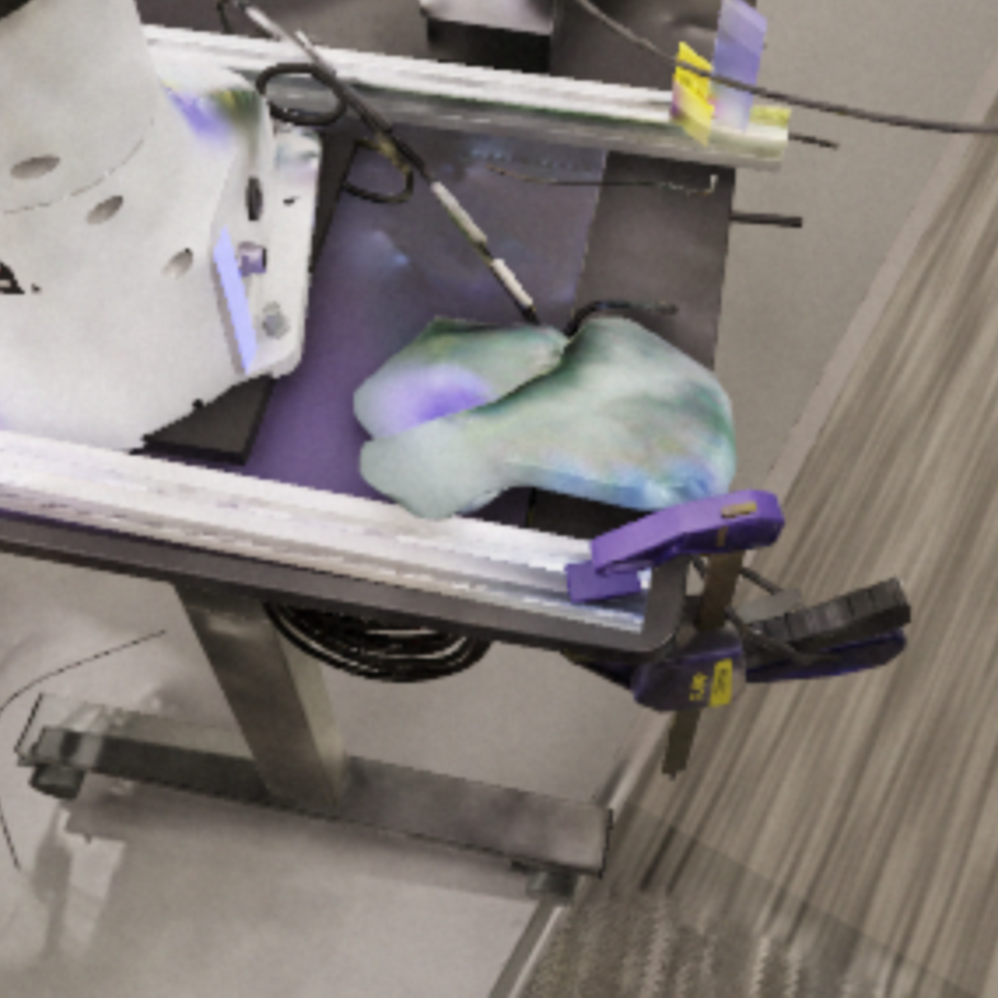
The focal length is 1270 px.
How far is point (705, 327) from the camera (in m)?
0.64
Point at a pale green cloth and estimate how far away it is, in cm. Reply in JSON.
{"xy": [506, 411], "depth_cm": 53.9}
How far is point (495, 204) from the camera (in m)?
0.67
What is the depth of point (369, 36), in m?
0.76
